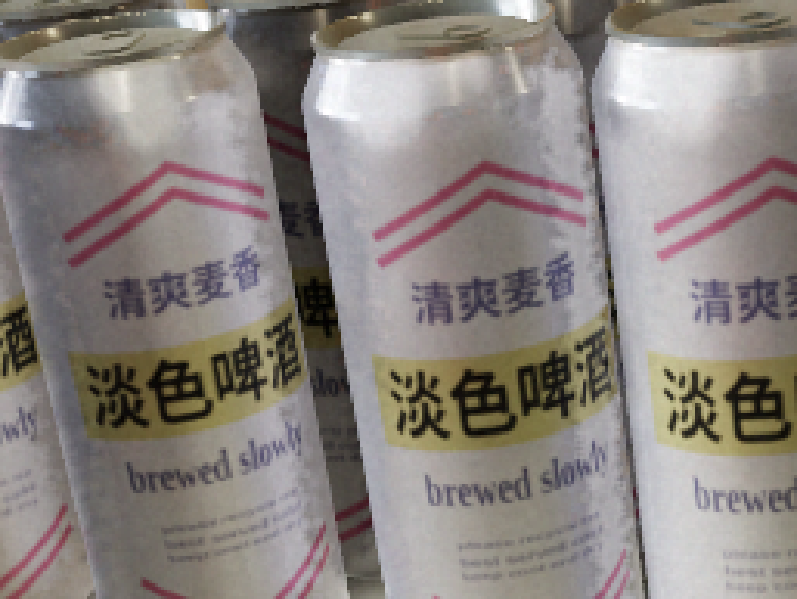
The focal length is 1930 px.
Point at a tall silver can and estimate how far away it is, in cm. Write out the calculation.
Location: (463, 498)
Edge pixels: (348, 376), (613, 332)
Size in the image = √((613 − 348)² + (376 − 332)²) = 269 px
Physical size ≈ 6.1 cm
Distance = focal length × physical size ÷ size in the image = 1930 × 6.1 ÷ 269 = 43.8 cm
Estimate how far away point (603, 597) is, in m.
0.46
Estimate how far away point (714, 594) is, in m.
0.43
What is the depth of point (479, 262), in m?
0.41
